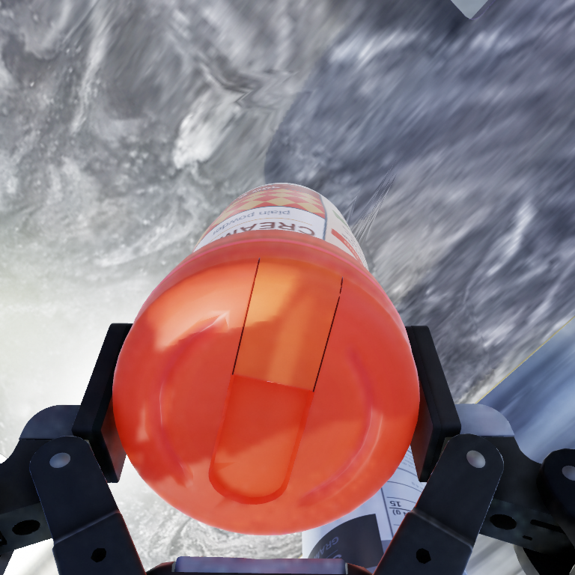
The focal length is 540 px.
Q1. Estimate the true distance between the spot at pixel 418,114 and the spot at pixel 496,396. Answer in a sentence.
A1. The actual distance between the spot at pixel 418,114 and the spot at pixel 496,396 is close to 1126 millimetres.

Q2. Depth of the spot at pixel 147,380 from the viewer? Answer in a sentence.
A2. From the lens, the spot at pixel 147,380 is about 120 millimetres away.

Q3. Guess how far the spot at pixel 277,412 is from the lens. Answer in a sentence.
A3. Relative to the camera, the spot at pixel 277,412 sits at a depth of 124 millimetres.

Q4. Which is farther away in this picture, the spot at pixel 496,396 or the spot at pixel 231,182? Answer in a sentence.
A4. Seen from the camera, of the spot at pixel 496,396 and the spot at pixel 231,182 the further one is the spot at pixel 496,396.

